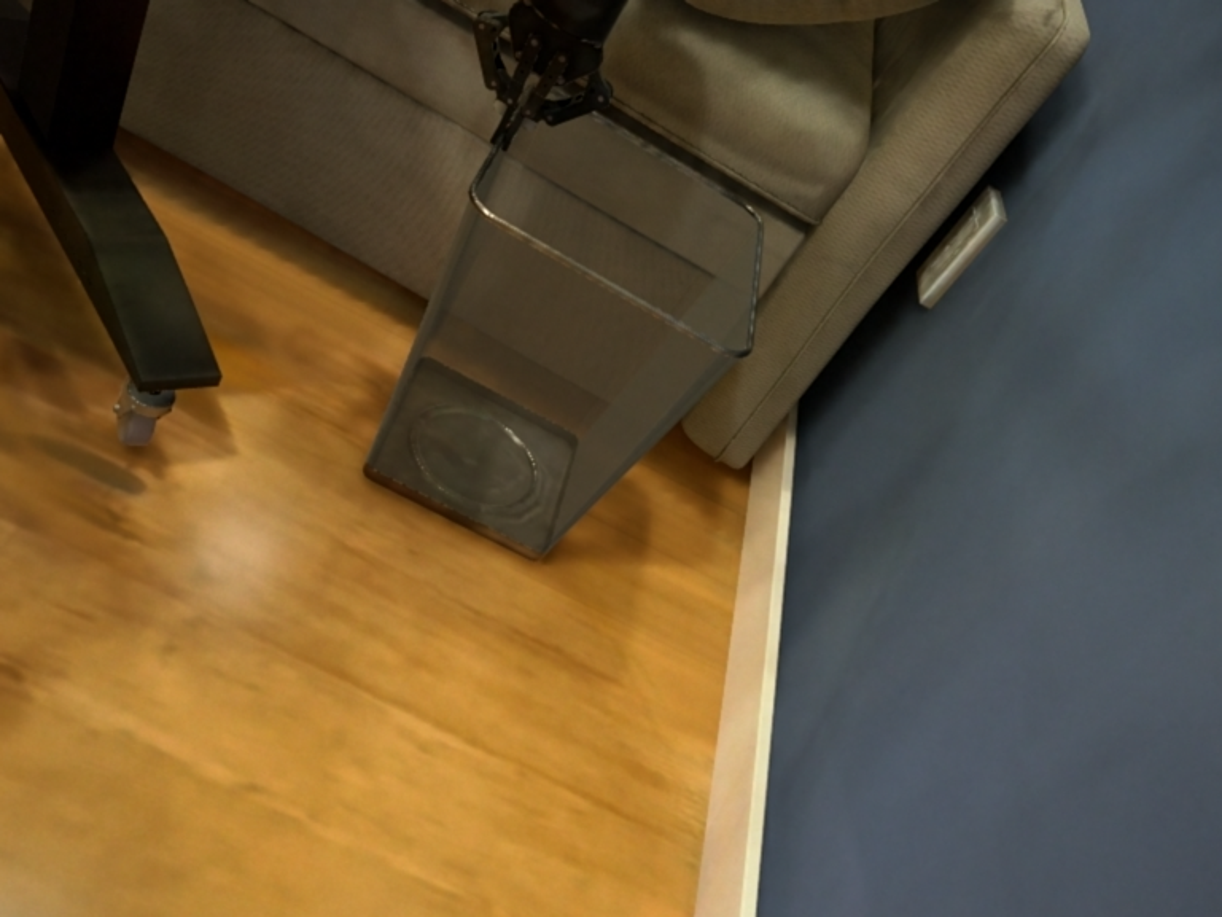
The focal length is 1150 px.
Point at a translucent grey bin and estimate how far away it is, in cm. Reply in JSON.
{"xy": [640, 263], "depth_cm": 118.9}
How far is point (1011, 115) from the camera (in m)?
1.097
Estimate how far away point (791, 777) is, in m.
0.998
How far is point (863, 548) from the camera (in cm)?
109.0
